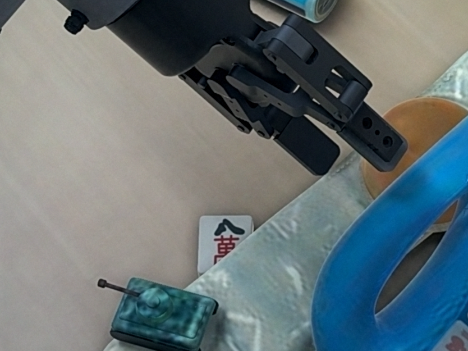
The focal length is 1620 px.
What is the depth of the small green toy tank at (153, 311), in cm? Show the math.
True size ≈ 3.9 cm
Edges: (143, 347), (161, 284)
Size in the image = sqrt((161 - 143)^2 + (347 - 284)^2) = 66 px
Depth = focal length * true size / size in the image = 1620 * 3.9 / 66 = 95.7 cm
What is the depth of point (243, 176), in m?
1.057
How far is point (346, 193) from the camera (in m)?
1.027
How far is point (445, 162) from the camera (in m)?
0.928
